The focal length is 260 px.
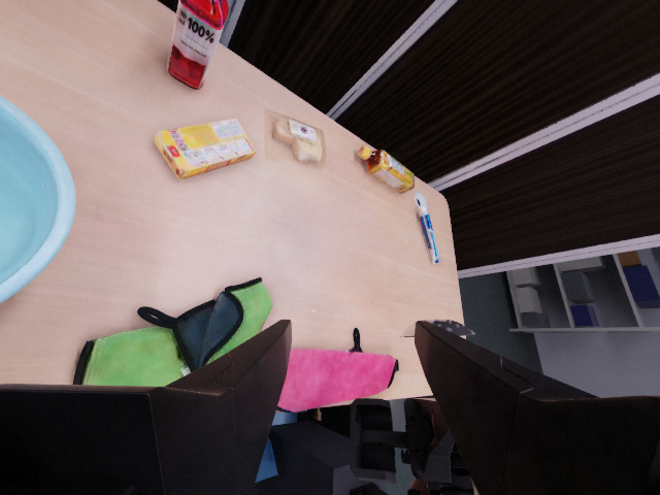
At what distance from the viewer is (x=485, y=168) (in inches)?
41.70

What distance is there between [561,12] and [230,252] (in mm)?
1122

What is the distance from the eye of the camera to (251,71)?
57.8 centimetres

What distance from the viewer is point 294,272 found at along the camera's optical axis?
1.692ft

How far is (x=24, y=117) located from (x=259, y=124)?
0.368 metres

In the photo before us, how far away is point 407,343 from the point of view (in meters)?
0.680

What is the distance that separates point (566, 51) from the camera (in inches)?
31.05

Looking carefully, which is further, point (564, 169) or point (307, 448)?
point (564, 169)

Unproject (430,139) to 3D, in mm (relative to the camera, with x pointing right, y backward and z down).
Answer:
(429, -1121, -464)

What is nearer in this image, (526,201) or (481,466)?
(481,466)

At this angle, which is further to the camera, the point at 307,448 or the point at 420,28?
the point at 420,28

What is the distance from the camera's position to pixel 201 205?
0.433 metres

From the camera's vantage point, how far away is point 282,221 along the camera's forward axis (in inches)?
20.81

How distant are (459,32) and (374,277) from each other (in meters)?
0.905

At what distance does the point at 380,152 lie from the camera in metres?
0.733

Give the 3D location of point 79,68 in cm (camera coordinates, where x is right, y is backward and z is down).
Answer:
(-37.3, -37.1, -26.5)

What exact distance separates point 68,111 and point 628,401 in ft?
1.825
